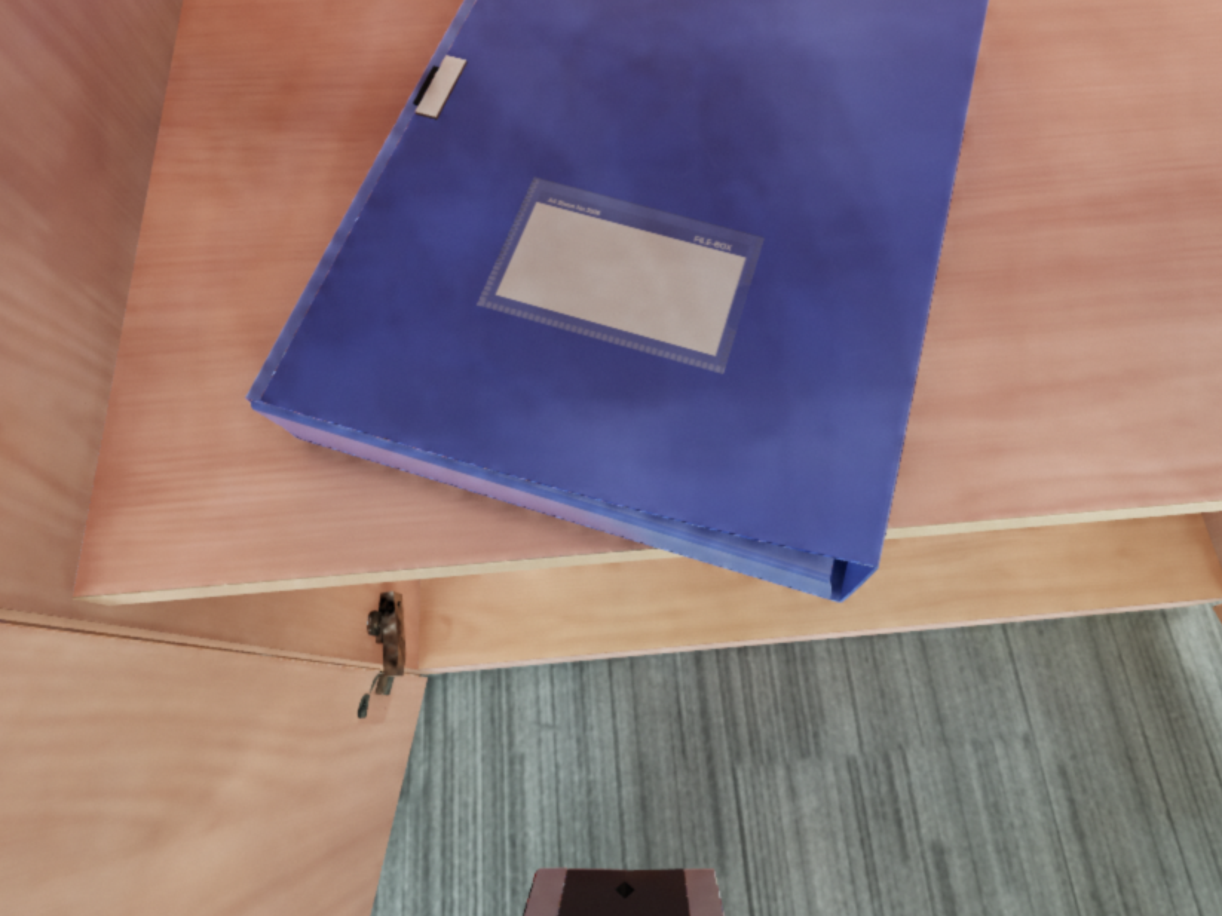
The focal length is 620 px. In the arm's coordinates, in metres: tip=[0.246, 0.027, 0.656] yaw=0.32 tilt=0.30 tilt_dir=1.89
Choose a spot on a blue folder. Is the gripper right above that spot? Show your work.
Blue folder: at (662, 276)
Where the gripper would land: (636, 733)
Offset right in the image ≈ 0.012 m
Offset up in the image ≈ 0.192 m
Image right, in the arm's axes = (cos(yaw), sin(yaw)) = (cos(0.32), sin(0.32)) = (0.949, 0.315)
Image up, in the arm's axes = (-sin(yaw), cos(yaw)) = (-0.315, 0.949)
Move = offset right · image right + offset up · image up = 0.012 · (0.949, 0.315) + 0.192 · (-0.315, 0.949) = (-0.049, 0.186) m
New position = tip + move = (0.246, 0.027) + (-0.049, 0.186) = (0.197, 0.213) m
Length of the move = √((-0.049)² + 0.186²) = 0.192 m
Lined up (within 0.02 m)? 0.192 ≥ 0.02, so no
